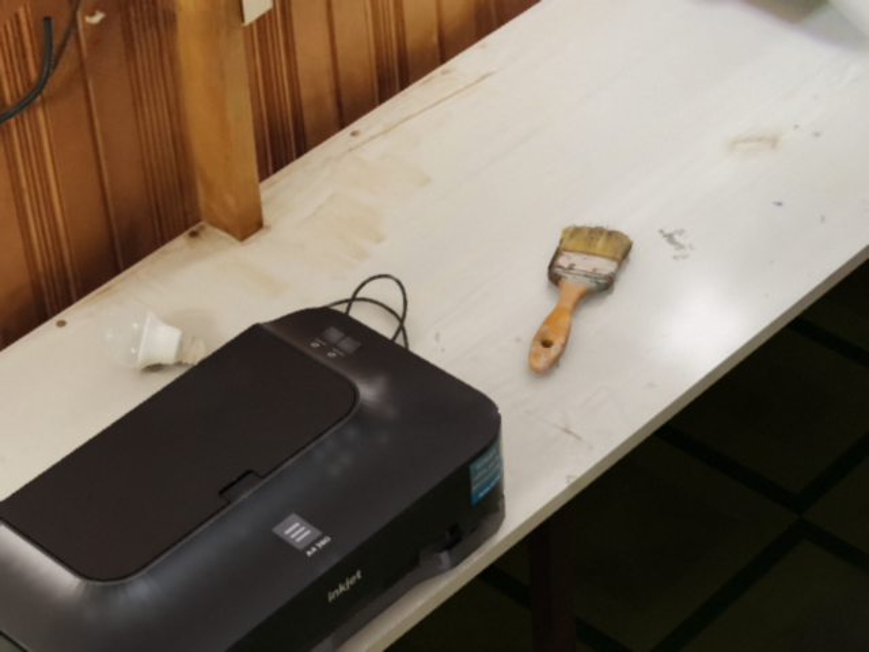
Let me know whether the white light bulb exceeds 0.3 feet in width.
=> Nope
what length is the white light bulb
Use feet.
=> 0.3 feet
